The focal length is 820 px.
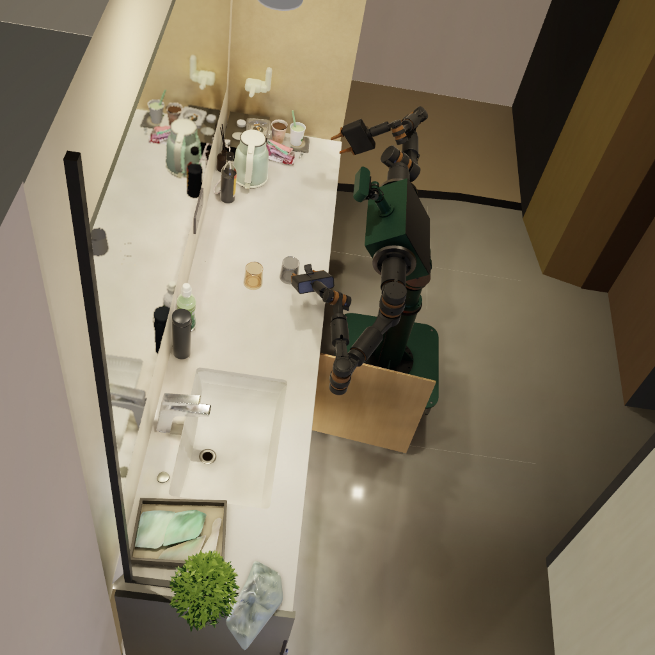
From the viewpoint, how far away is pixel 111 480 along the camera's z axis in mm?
1957

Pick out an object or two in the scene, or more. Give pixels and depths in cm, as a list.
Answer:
- clear plastic bag [242,627]: 241.1 cm
- potted plant [206,600]: 224.2 cm
- chrome tap [169,400]: 265.4 cm
- drinking glass [253,278]: 318.9 cm
- rectangular tray [167,533]: 255.4 cm

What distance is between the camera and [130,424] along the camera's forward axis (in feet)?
7.489

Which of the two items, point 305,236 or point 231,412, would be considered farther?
point 305,236

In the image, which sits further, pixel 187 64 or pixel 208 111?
pixel 208 111

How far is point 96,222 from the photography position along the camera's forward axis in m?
1.560

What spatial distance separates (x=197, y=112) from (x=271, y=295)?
2.637 feet

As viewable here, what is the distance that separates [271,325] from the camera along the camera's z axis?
10.320 ft

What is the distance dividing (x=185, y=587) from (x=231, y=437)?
803 mm

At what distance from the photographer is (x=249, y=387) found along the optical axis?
9.962 ft

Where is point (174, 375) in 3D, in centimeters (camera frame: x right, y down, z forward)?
(-55.3, 17.4, 294.4)

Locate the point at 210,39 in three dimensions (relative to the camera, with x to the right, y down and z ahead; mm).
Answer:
(-403, -991, 2810)

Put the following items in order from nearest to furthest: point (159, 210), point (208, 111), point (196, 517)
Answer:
point (159, 210), point (196, 517), point (208, 111)

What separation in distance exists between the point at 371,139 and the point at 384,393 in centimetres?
110.0

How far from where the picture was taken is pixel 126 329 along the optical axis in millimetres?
2030

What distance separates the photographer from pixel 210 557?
7.667 feet

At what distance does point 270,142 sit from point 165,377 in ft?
4.339

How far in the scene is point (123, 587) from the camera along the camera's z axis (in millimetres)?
2453
